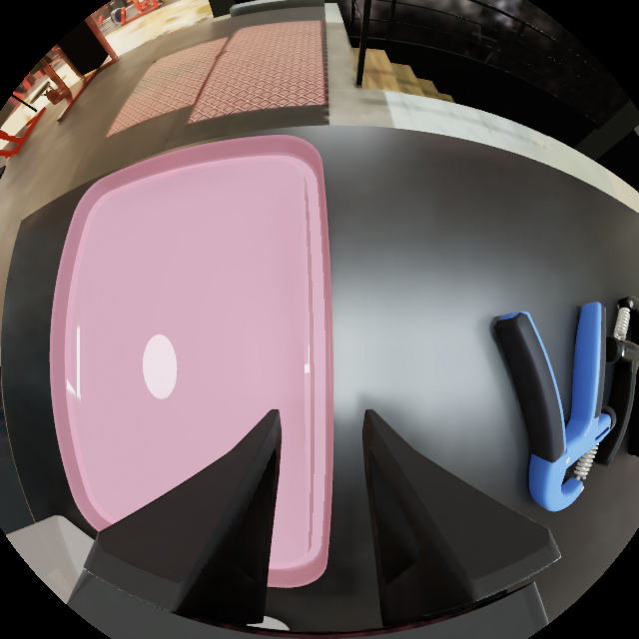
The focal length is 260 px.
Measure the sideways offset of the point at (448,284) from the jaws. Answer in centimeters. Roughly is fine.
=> right by 7
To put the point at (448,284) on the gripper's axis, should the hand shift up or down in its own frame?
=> up
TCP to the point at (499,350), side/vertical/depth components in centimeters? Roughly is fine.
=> right by 10; up by 1; forward by 4
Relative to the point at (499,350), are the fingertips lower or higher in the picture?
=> lower
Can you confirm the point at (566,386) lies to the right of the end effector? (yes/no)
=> yes
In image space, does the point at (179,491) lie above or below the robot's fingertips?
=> below
